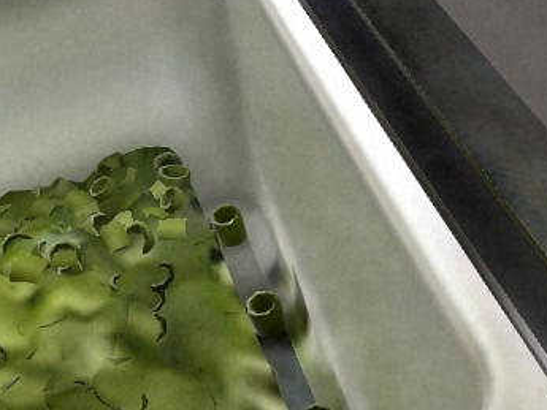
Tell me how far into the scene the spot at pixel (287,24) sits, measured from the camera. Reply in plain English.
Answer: Roughly 10.6 cm from the viewpoint.
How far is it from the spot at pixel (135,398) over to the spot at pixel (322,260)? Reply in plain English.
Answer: Close to 3.2 cm.
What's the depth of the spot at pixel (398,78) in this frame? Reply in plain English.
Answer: I'd estimate 9.5 cm.
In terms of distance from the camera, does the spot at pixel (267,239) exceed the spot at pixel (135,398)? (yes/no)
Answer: yes
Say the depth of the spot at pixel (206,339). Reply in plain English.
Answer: Estimated at 13.9 cm.
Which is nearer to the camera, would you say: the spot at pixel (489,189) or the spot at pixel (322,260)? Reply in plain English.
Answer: The nearer one is the spot at pixel (489,189).
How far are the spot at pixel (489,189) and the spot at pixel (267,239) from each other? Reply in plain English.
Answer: It comes to 8.9 cm.
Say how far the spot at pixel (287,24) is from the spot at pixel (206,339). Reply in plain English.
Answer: They're about 5.3 cm apart.
